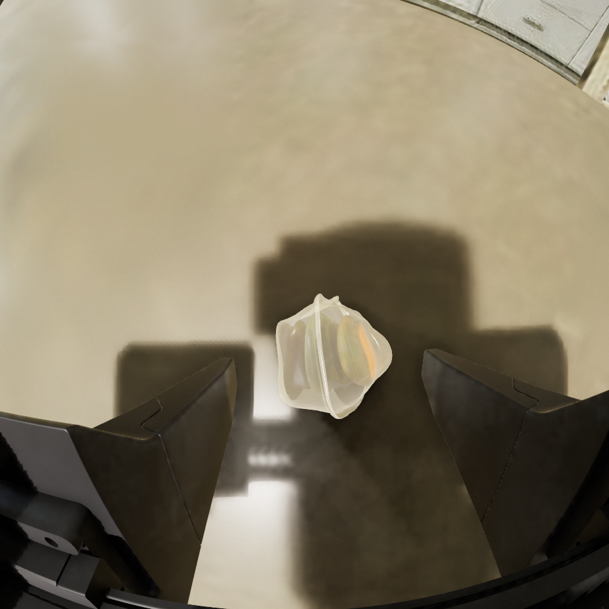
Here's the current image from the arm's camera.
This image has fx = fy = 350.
- Say which is nearer to the lens: the clear plastic food container at x=351, y=357 or pixel x=38, y=69. Answer in a sentence.
- The clear plastic food container at x=351, y=357 and pixel x=38, y=69 differ in depth, and the closer of them is the clear plastic food container at x=351, y=357.
- Estimate depth: pixel x=268, y=208. Answer in a sentence.
- Pixel x=268, y=208 has a depth from the camera of 0.144 m.
- Pixel x=198, y=311 — depth? Answer in a sentence.
- The range from the camera to pixel x=198, y=311 is 0.134 m.
- What's the straight distance from the clear plastic food container at x=351, y=357 over to pixel x=602, y=200? Answer in a sentence.
- The real-world distance between the clear plastic food container at x=351, y=357 and pixel x=602, y=200 is approximately 0.194 m.
- Range to pixel x=213, y=172? Answer in a sentence.
- The z-distance from the camera to pixel x=213, y=172 is 0.148 m.
- I'd like the distance from the camera to pixel x=531, y=64. Answer in a sentence.
- The camera sees pixel x=531, y=64 at a depth of 0.178 m.
- Range to pixel x=602, y=200? Answer in a sentence.
- Pixel x=602, y=200 has a depth from the camera of 0.152 m.
